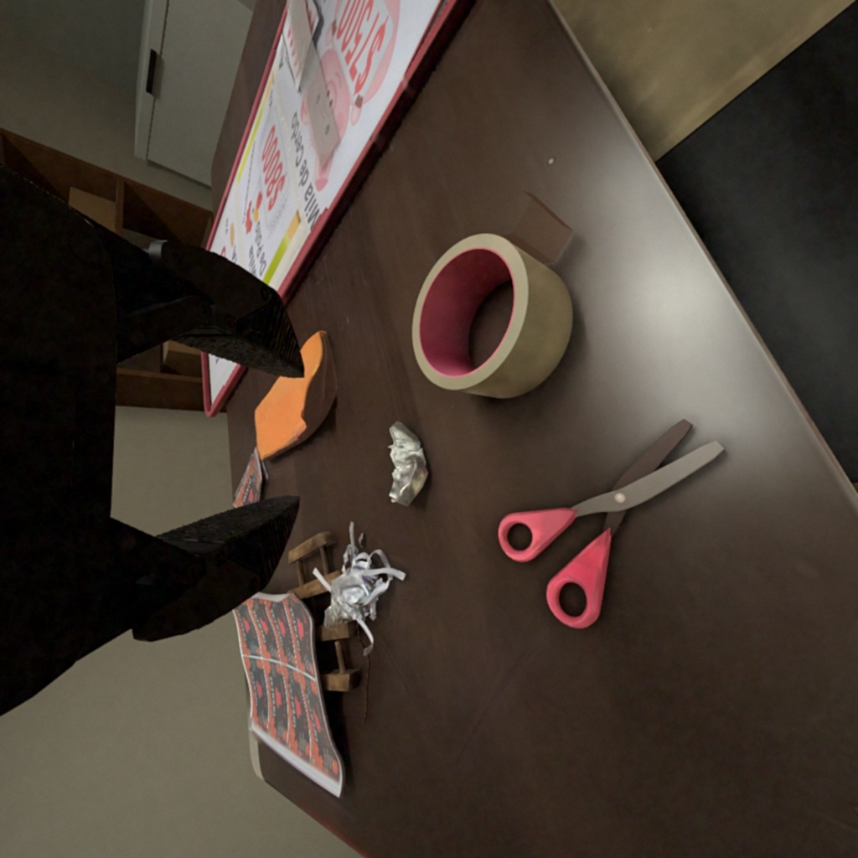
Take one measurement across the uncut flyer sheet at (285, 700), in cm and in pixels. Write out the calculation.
Actual span ≈ 21.3 cm
Endpoints: (263, 593), (300, 771)
Span in pixels = √((300 - 263)² + (771 - 593)²) = 182 px
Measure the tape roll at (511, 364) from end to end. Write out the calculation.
Actual span ≈ 11.6 cm
Endpoints: (430, 380), (562, 249)
Span in pixels = √((562 - 430)² + (380 - 249)²) = 186 px
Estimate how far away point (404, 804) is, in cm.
31.3
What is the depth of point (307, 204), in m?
0.481
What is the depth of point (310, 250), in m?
0.474
